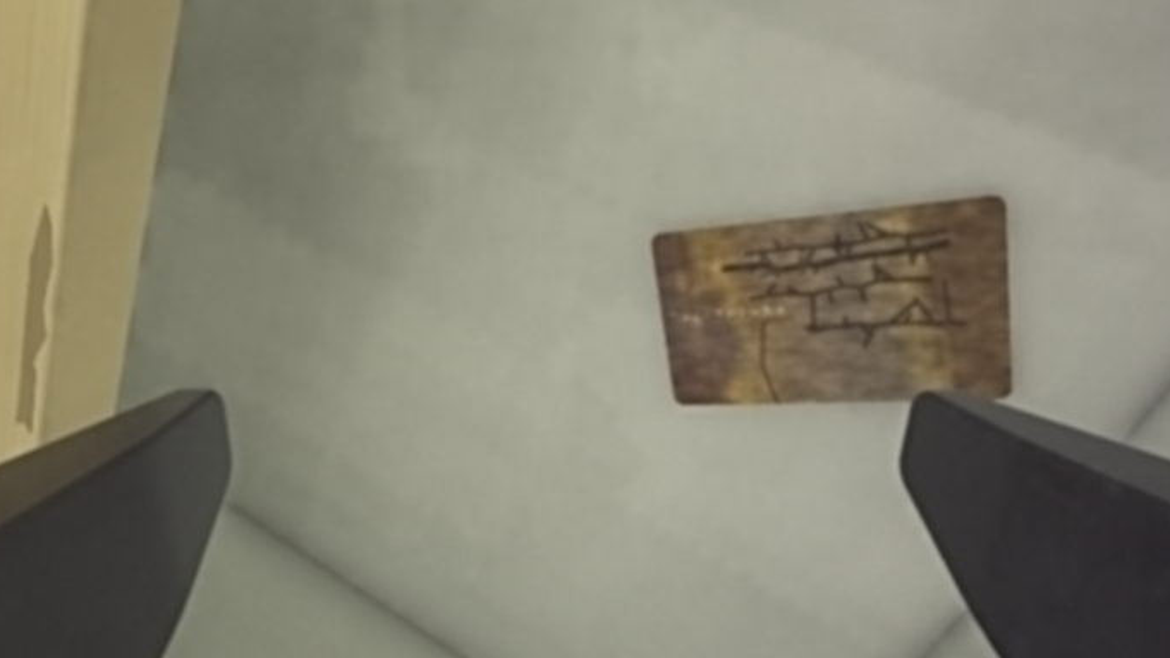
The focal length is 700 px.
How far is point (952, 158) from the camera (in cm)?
17.2
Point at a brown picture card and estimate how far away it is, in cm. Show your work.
Location: (722, 289)
Edges: (828, 213), (834, 403)
Size in the image = √((834 − 828)² + (403 − 213)²) = 190 px
True size ≈ 5.4 cm
Distance = focal length × true size ÷ size in the image = 700 × 5.4 ÷ 190 = 19.9 cm
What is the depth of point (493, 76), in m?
0.207
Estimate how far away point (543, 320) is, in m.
0.224
